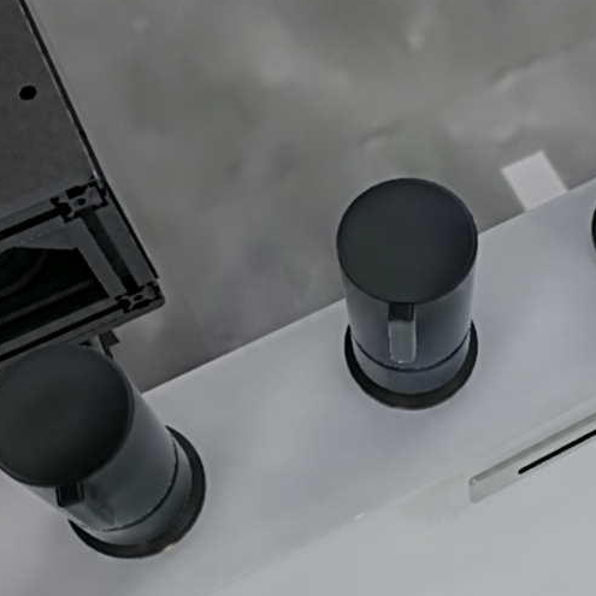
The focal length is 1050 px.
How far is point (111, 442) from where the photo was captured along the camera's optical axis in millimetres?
273

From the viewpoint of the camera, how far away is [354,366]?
1.162 feet

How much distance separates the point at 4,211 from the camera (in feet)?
1.883

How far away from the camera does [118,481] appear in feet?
0.931

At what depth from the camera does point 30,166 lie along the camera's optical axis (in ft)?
1.891

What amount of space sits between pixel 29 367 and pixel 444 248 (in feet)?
0.377

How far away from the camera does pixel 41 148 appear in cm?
58.1

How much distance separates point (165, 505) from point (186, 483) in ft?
0.046

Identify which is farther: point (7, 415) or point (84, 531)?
point (84, 531)

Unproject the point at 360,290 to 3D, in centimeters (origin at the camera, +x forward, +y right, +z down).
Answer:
(28.5, 1.7, -0.2)

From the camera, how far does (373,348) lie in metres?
0.319

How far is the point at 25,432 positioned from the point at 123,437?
0.025m

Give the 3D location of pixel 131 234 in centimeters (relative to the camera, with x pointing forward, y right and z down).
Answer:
(65.2, -9.9, -3.8)

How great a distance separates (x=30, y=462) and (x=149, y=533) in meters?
0.069

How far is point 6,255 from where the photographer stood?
2.403ft
